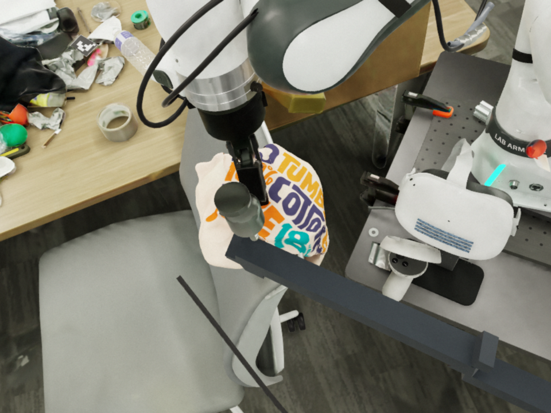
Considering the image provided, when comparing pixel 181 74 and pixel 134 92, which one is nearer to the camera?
pixel 181 74

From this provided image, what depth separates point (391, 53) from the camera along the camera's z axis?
1.158m

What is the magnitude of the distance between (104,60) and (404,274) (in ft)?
3.141

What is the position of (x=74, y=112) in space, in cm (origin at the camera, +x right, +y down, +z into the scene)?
(-50.8, -23.7, 133.1)

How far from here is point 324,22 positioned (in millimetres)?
405

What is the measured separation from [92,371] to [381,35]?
3.311ft

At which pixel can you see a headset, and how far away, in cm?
(435, 221), 80.7 cm

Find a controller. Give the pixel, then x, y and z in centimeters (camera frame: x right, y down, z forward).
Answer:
[404, 271], at (21.6, 10.9, 90.5)

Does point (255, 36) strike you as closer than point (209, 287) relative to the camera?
Yes

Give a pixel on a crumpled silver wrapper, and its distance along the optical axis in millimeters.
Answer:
(64,70), 1370 millimeters

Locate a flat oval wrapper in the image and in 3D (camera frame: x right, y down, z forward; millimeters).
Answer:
[114,11], at (-452, -549, 1484)

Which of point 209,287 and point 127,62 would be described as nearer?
point 209,287

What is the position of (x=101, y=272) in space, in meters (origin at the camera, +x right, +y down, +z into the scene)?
(-0.422, 0.159, 1.278)

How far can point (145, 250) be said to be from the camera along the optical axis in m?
1.308

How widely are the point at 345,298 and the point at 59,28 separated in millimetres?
1289

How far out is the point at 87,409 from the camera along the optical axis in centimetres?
111.4

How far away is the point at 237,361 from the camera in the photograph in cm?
91.8

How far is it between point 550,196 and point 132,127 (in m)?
0.893

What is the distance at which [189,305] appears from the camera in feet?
4.091

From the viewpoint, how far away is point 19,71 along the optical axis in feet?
4.350

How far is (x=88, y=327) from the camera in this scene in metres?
1.216
